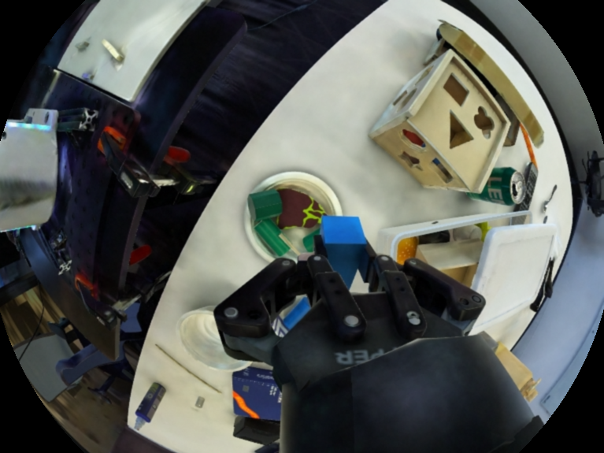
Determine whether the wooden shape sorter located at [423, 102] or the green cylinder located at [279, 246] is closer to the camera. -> The wooden shape sorter.
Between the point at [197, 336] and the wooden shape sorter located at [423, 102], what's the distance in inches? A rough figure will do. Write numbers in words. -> Twenty-one inches.
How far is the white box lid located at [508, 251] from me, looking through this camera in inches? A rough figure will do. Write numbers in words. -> Nine inches.
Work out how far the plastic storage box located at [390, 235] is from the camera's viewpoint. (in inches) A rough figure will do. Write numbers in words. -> Eleven inches.
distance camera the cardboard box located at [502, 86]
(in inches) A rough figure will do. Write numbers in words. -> Eight inches.
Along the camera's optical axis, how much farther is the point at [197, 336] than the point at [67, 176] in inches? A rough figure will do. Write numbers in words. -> Eight inches.
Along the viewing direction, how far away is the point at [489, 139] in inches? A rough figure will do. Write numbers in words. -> Eight inches.
